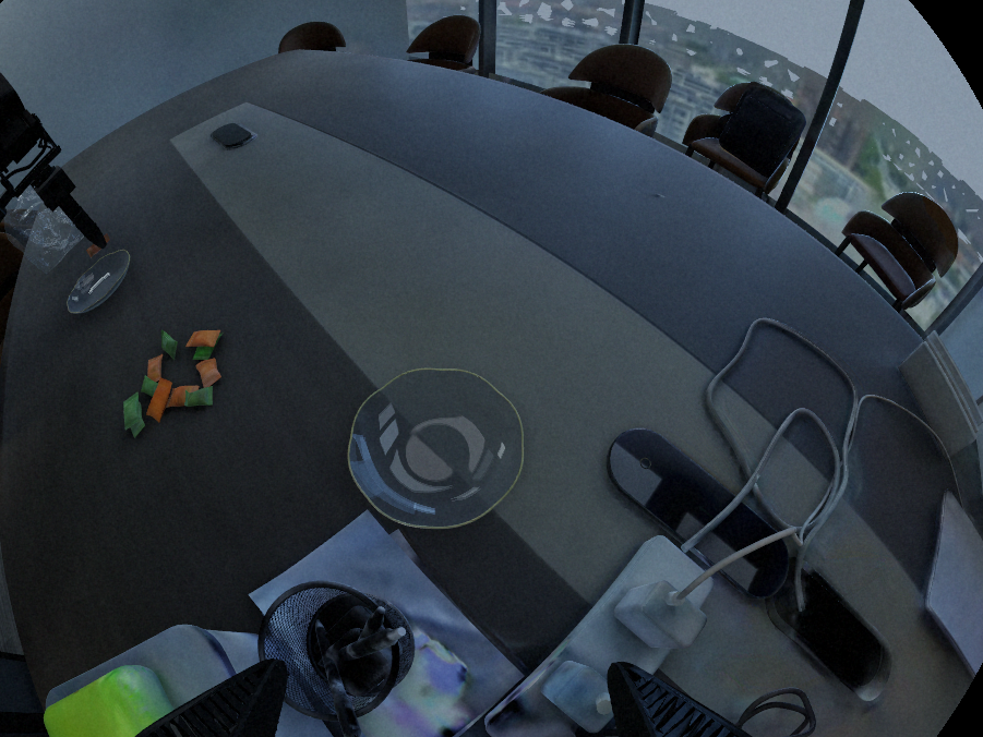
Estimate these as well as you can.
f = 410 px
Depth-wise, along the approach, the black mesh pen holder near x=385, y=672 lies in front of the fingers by 58 mm.
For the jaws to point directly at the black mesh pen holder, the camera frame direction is down.
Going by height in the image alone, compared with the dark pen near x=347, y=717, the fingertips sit higher.
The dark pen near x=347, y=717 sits 137 mm from the gripper's fingertips.
